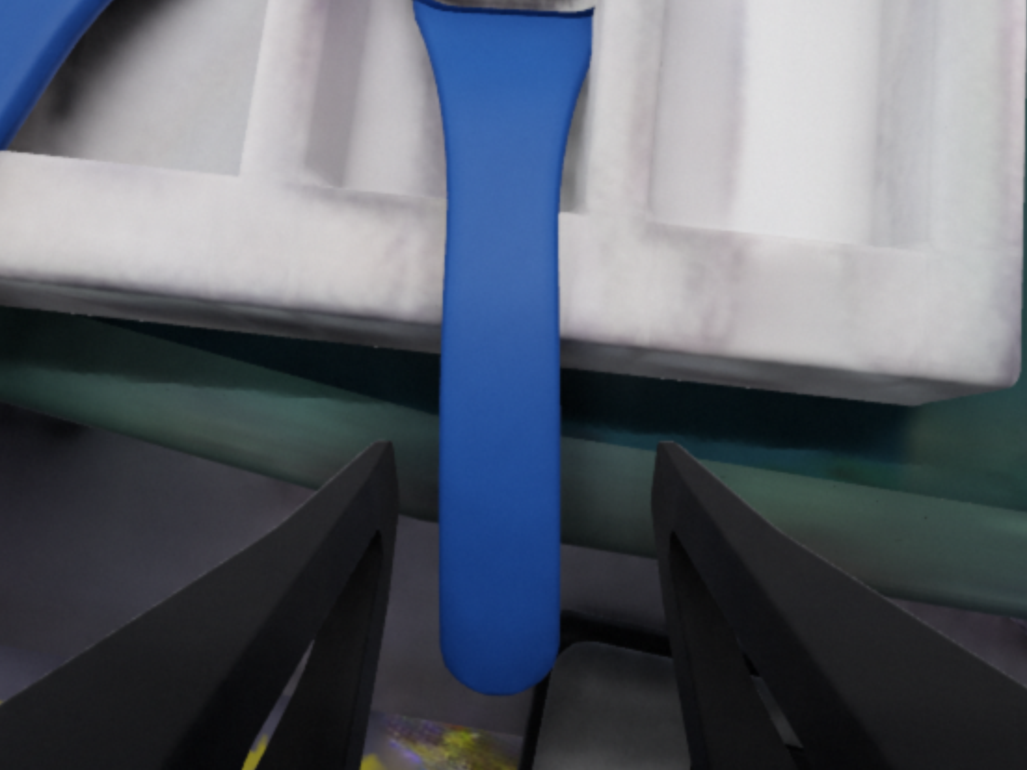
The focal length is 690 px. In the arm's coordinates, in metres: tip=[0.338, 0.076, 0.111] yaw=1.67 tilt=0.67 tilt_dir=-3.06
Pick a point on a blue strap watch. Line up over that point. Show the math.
Blue strap watch: at (501, 313)
Spot straight below the gripper: (523, 461)
Gap right in the image ≈ -0.004 m
Gap up in the image ≈ 0.026 m
Image right, in the arm's axes = (cos(yaw), sin(yaw)) = (cos(1.67), sin(1.67)) = (-0.099, 0.995)
Image up, in the arm's axes = (-sin(yaw), cos(yaw)) = (-0.995, -0.099)
Move = gap right × image right + gap up × image up = -0.004 × (-0.099, 0.995) + 0.026 × (-0.995, -0.099) = (-0.025, -0.007) m
New position = tip + move = (0.338, 0.076) + (-0.025, -0.007) = (0.313, 0.069) m
Length of the move = √((-0.025)² + (-0.007)²) = 0.026 m
Lined up before moving (within 0.02 m)? 0.026 ≥ 0.02, so no
